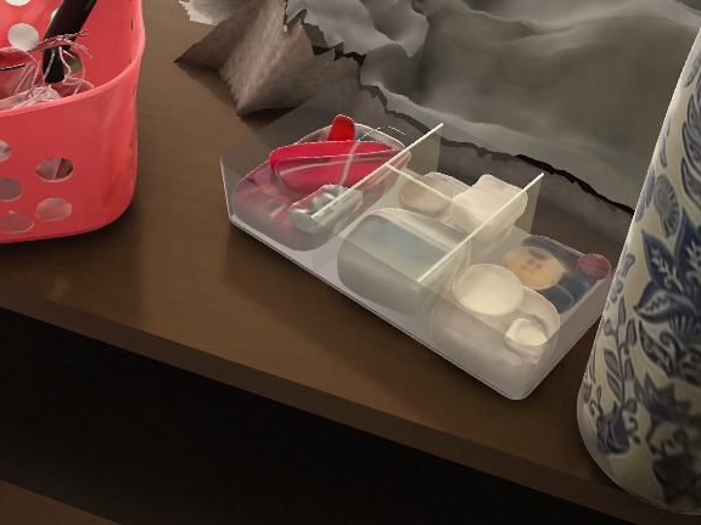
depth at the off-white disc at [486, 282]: 36.3 cm
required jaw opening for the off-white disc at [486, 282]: 2.8 cm
